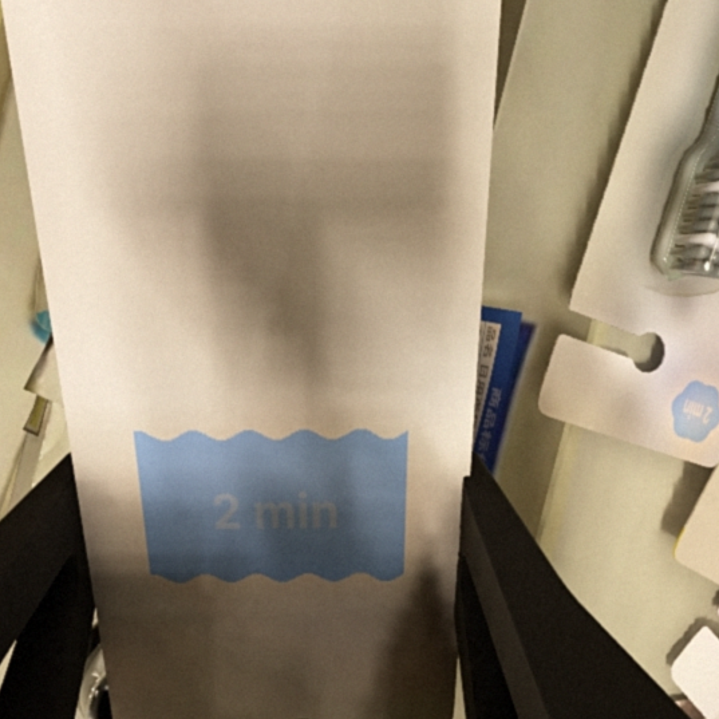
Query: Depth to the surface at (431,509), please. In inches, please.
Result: 4.5 inches or so.
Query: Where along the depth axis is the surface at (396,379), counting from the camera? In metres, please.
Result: 0.105 metres from the camera.
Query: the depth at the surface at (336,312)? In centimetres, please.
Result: The surface at (336,312) sits about 10.1 centimetres away.
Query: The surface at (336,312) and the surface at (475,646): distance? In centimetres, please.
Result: They're about 5.0 centimetres apart.
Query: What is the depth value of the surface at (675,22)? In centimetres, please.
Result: Around 17.4 centimetres.
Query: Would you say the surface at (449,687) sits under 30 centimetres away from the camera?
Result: yes
